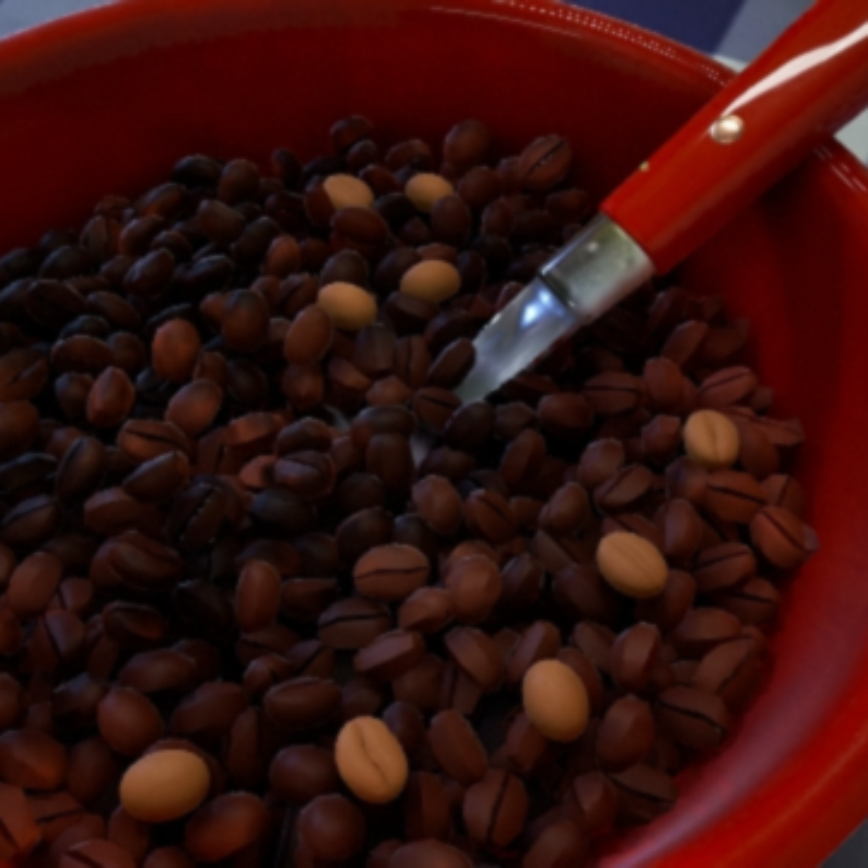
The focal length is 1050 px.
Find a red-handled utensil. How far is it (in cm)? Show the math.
Pixel: (717, 184)
Edge pixels: (675, 134), (738, 212)
Apparent size = sqrt((738 - 675)^2 + (212 - 134)^2) = 100 px
Actual size: about 1.5 cm
Depth = focal length * actual size / apparent size = 1050 * 1.5 / 100 = 15.8 cm
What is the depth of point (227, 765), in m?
0.126
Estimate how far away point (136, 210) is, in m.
0.180
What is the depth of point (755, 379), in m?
0.157
